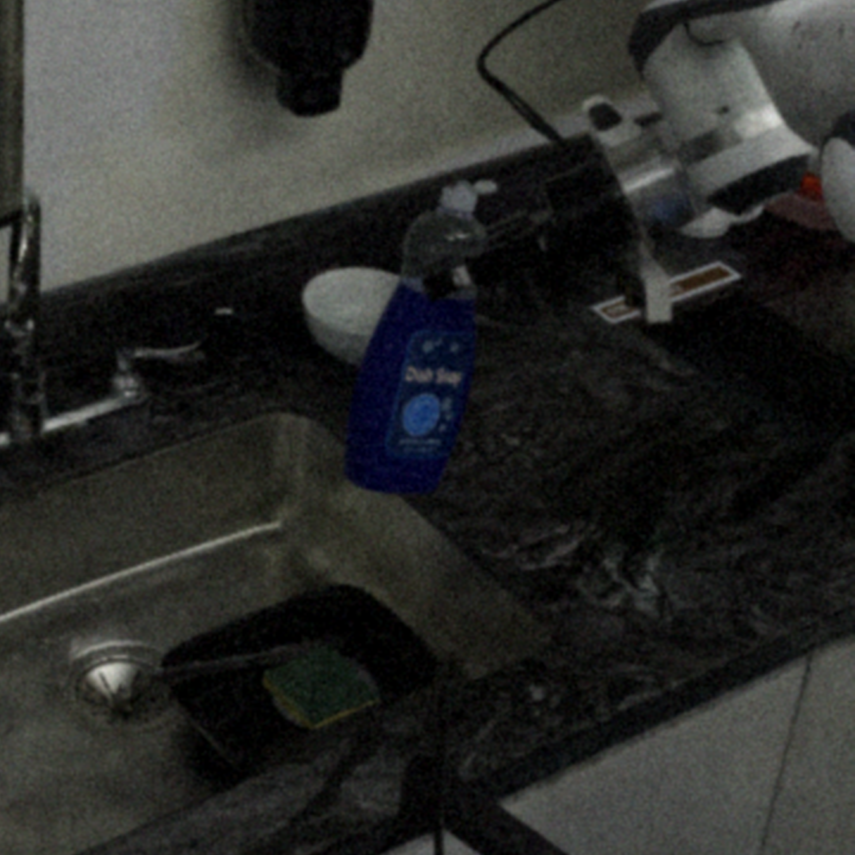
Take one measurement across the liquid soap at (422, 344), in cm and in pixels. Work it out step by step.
Real span ≈ 24.8 cm
Endpoints: (385, 493), (457, 209)
Span in the image = √((457 - 385)² + (493 - 209)²) = 293 px
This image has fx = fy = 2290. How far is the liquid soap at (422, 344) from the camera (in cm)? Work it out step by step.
Depth = focal length × real span / span in the image = 2290 × 24.8 / 293 = 193.8 cm
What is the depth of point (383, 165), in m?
2.258
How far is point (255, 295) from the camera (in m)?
2.219
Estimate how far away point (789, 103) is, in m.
1.568
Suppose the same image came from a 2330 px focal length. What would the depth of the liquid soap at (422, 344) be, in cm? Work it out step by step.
Depth = focal length × real span / span in the image = 2330 × 24.8 / 293 = 197.2 cm
